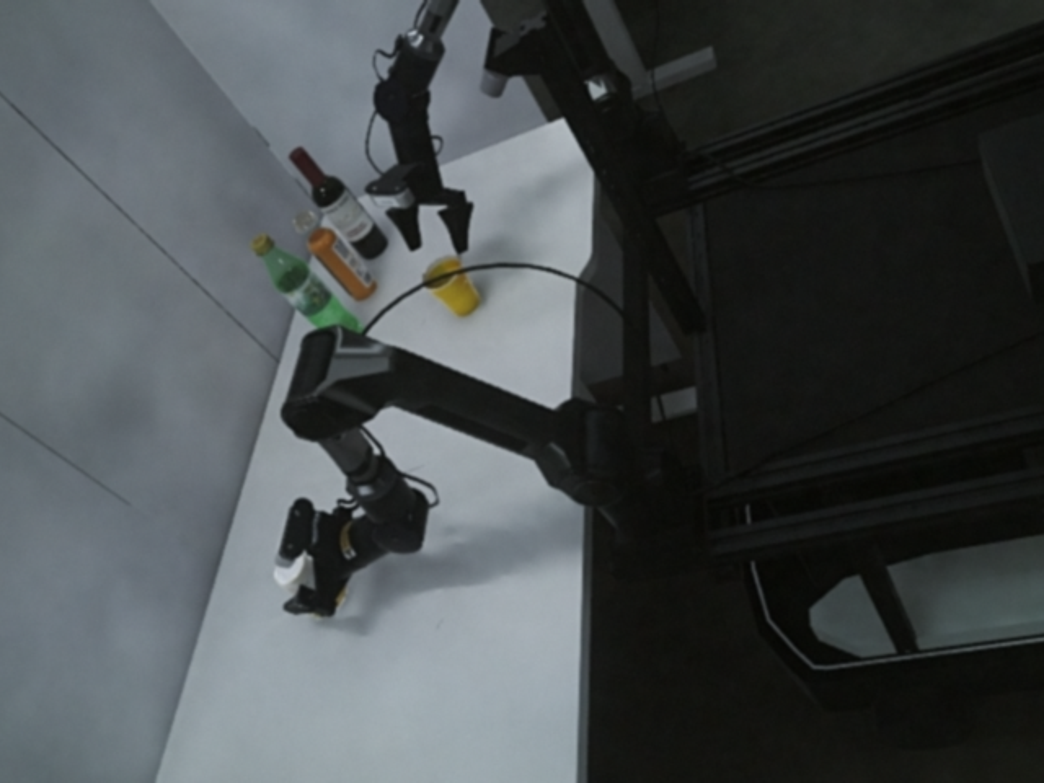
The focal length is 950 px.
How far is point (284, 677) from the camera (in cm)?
122.8
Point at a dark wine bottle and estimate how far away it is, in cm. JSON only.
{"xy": [351, 222], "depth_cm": 166.7}
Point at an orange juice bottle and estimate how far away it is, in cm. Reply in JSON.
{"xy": [338, 260], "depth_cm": 159.6}
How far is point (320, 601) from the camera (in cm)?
115.6
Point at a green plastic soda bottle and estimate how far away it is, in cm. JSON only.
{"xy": [283, 268], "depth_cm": 146.5}
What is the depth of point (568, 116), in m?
1.019
